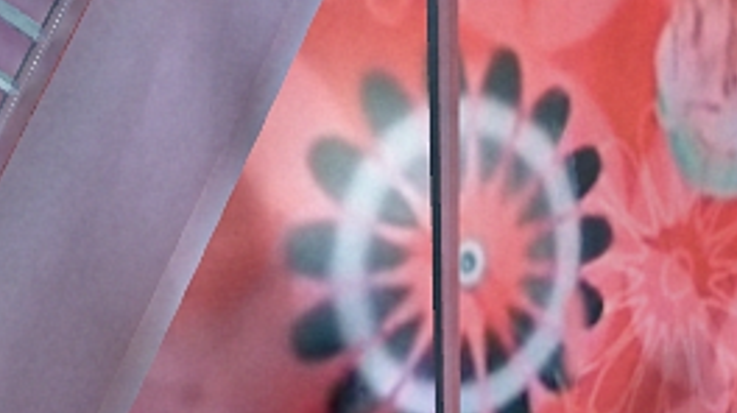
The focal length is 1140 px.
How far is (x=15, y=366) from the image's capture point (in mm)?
180

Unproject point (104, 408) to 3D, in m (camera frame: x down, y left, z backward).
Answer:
(0.029, 0.036, -0.165)

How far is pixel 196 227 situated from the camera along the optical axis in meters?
0.17

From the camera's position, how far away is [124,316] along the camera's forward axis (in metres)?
0.17

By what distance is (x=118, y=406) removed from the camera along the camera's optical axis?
16.5 centimetres

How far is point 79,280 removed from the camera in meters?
0.18

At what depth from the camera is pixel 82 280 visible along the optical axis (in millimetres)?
179

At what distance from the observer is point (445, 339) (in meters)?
0.06

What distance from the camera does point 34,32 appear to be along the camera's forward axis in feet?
0.66

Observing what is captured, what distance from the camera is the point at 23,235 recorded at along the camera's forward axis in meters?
0.19
